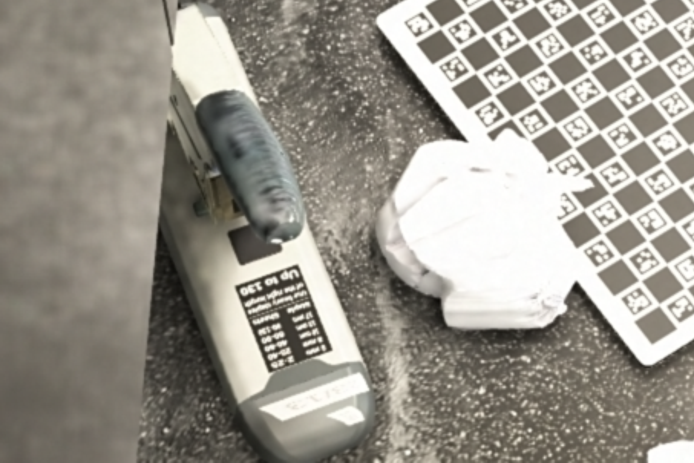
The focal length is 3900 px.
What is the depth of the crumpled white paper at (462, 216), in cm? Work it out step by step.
True size ≈ 12.4 cm
Edge pixels: (401, 177), (571, 286)
Size in the image = √((571 - 401)² + (286 - 177)²) = 202 px
Depth = focal length × true size / size in the image = 3900 × 12.4 / 202 = 239.4 cm
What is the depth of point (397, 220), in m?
2.383
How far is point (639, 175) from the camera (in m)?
2.438
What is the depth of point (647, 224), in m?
2.420
